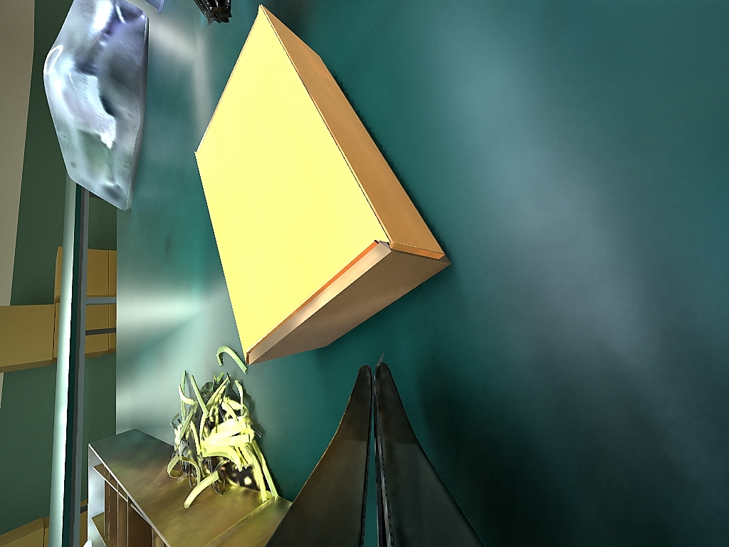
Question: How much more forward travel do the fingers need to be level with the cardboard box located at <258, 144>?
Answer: 92 millimetres

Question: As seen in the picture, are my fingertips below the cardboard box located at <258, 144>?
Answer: yep

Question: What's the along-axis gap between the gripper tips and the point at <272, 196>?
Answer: 66 millimetres

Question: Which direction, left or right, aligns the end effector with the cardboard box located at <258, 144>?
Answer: left

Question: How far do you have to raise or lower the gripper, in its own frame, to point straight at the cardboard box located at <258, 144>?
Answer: up 72 millimetres

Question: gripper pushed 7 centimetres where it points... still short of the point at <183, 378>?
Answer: yep

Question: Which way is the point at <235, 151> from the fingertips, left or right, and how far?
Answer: left 89 millimetres

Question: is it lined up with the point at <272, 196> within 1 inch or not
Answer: nope

